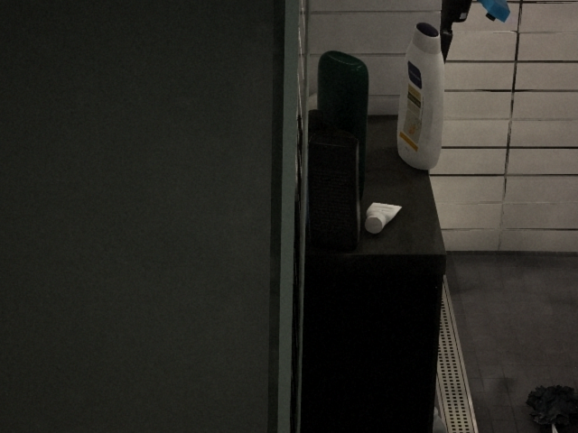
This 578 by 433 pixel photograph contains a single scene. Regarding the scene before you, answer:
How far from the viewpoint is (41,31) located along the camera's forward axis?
295.6 centimetres

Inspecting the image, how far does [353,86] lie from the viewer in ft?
8.753

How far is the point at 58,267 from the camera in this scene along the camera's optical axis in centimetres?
317.7

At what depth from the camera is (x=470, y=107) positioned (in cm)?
426.9

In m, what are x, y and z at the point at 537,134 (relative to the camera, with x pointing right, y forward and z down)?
(0.581, 4.311, -0.191)

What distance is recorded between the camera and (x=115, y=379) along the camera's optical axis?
10.815 feet

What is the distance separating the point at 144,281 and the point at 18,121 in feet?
1.214

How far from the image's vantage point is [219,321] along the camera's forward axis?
3.243 metres

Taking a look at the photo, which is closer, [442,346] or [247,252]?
[247,252]

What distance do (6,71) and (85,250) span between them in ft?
1.167

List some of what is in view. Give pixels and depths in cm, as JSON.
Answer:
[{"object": "white tube", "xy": [387, 208], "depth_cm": 274.1}, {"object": "black bottle", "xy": [324, 168], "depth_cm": 259.3}, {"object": "dark bath puff", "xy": [554, 412], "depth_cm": 380.5}, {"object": "white bottle", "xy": [425, 67], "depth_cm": 278.5}]

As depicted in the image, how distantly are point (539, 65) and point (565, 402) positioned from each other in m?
0.840

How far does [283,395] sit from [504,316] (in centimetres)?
156.6

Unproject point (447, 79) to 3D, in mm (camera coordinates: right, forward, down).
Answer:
(363, 4230, -314)

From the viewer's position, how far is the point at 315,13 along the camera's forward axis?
294.5 cm

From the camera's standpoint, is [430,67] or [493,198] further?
[493,198]

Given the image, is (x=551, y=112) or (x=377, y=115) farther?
(x=551, y=112)

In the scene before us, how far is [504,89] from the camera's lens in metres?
4.260
